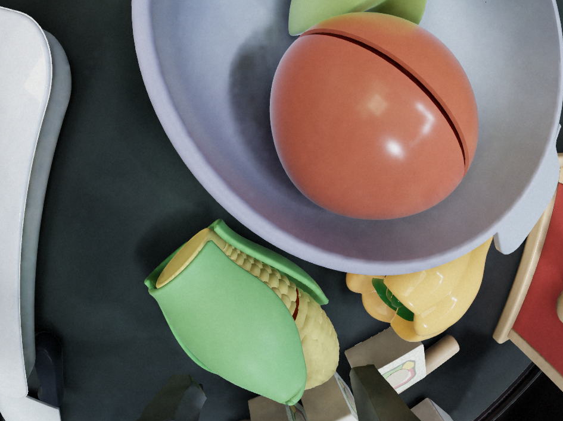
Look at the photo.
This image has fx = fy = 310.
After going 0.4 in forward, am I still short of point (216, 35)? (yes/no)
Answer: yes
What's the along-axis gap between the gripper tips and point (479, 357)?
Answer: about 1.9 in
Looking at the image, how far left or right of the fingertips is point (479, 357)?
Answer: right: 6.8 in
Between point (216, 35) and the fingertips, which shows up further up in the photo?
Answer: point (216, 35)
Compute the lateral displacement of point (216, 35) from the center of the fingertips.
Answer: left: 0.7 in
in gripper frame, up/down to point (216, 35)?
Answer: up: 4.6 in
